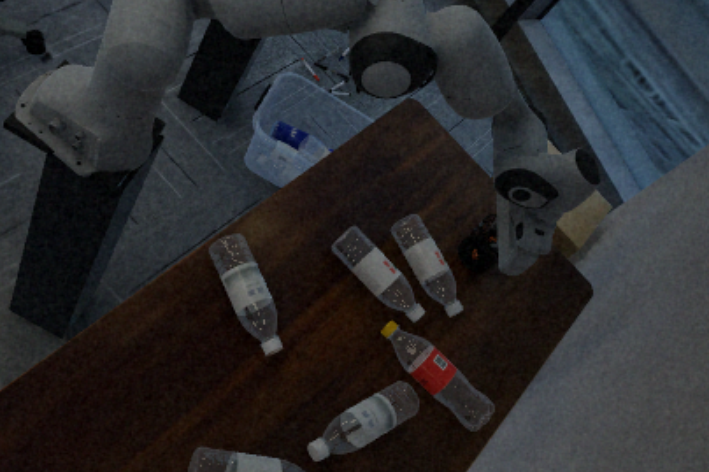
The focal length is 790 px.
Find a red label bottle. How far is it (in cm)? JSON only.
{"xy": [429, 367], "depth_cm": 137.0}
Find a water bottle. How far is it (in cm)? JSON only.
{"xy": [378, 274], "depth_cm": 141.7}
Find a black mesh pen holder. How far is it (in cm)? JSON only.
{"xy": [474, 265], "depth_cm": 160.5}
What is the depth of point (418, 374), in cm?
137.6
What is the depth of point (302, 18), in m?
1.04
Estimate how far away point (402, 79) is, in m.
1.05
